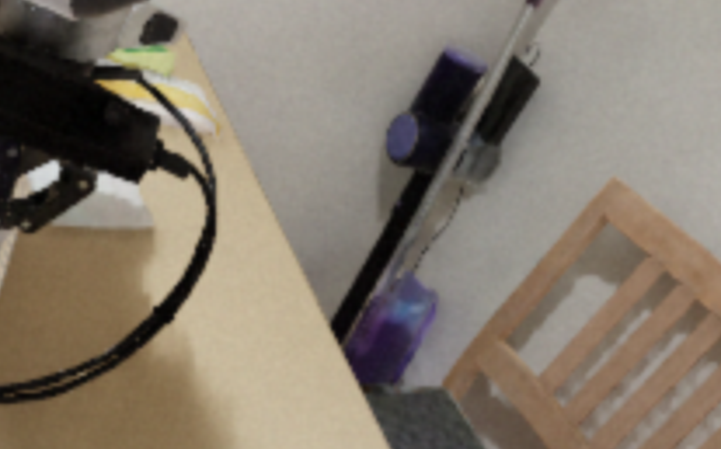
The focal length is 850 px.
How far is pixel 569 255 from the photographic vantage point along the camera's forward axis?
127.8 centimetres

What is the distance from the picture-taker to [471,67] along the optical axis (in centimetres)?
143.3

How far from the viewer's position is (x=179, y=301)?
499 millimetres

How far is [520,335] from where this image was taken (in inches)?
58.55

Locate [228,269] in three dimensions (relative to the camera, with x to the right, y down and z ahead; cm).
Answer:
(-11.9, 3.9, 77.0)

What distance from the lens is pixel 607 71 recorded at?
1413 millimetres

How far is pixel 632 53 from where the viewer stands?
1378mm

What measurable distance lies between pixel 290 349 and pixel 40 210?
262 millimetres

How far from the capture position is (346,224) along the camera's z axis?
1683mm

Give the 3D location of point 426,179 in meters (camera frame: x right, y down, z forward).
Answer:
(0.121, -0.085, 1.530)

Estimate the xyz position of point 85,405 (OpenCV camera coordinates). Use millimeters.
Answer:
(-180, 117, 569)

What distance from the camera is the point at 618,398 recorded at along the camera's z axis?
4.323ft

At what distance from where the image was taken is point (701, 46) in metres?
1.28
